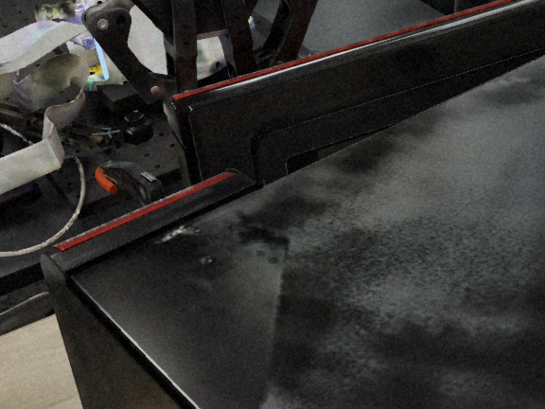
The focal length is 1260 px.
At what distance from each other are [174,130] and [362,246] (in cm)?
17.4

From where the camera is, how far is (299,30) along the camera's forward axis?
27.76 inches

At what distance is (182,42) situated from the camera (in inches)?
26.94

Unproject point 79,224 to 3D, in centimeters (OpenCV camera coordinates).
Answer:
(-16.8, 1.8, 109.6)

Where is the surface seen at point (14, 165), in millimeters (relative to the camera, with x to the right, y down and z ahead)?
(-218, -33, 1063)

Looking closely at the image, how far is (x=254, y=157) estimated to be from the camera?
672 millimetres

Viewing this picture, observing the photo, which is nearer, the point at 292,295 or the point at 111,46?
the point at 292,295

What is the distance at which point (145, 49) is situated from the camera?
1.178 metres

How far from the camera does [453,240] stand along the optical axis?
1.727ft

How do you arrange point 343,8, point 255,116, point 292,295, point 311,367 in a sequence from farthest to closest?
point 343,8
point 255,116
point 292,295
point 311,367

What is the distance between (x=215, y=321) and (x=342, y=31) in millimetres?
868

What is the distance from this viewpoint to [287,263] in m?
0.529

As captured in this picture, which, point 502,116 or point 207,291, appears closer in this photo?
point 207,291

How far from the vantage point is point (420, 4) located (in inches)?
53.62

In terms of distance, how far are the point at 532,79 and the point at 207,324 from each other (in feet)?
0.750

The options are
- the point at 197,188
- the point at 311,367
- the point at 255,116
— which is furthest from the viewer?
the point at 255,116

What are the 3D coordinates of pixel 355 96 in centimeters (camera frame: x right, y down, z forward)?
(4.4, -5.8, 67.4)

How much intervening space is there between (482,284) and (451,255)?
0.93 inches

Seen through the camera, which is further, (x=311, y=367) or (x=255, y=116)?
(x=255, y=116)

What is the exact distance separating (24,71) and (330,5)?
0.342m

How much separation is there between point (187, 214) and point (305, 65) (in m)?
0.141

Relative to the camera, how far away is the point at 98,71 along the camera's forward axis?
48.17 inches

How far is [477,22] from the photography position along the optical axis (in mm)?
682
